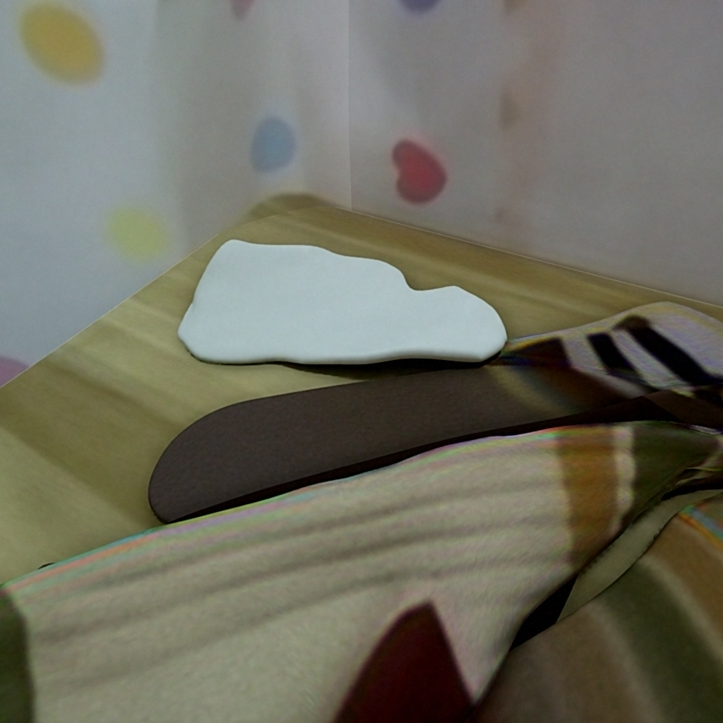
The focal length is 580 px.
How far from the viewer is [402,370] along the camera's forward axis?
244 mm

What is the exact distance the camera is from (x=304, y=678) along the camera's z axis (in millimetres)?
139

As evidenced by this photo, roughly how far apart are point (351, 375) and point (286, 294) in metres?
0.058

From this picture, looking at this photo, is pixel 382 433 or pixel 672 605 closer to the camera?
pixel 672 605

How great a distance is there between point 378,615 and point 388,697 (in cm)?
1.8

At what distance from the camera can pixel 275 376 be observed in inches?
9.73

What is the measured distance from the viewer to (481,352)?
228 mm

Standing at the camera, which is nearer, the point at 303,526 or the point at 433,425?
the point at 303,526

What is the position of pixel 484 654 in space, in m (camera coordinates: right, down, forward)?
(0.030, 0.072, 0.141)

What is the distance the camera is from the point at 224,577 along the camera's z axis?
0.505ft

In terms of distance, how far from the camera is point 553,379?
8.73 inches

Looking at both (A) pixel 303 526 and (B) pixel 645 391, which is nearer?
(A) pixel 303 526

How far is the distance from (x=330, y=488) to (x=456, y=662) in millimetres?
53

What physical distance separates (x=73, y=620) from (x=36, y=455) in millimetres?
99

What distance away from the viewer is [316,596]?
0.490 feet

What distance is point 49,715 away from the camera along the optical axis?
0.134 m

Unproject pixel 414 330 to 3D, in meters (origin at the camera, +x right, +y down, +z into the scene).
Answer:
(0.022, -0.013, 0.240)
